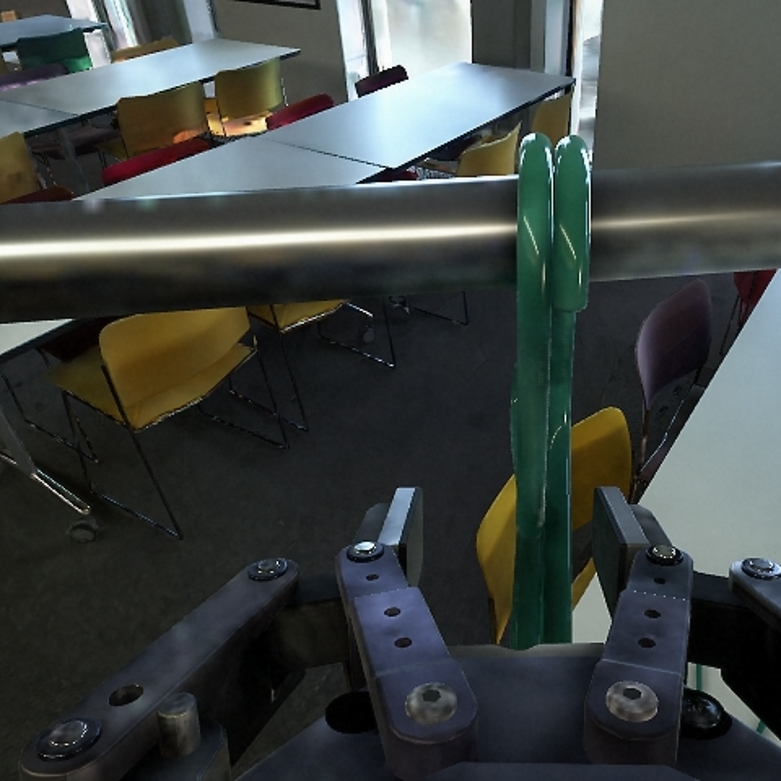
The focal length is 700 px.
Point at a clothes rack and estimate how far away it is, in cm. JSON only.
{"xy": [189, 254], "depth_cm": 14.6}
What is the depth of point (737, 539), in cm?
118.4
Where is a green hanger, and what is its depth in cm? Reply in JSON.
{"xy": [537, 171], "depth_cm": 14.5}
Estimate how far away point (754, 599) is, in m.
0.13
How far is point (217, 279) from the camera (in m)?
0.15
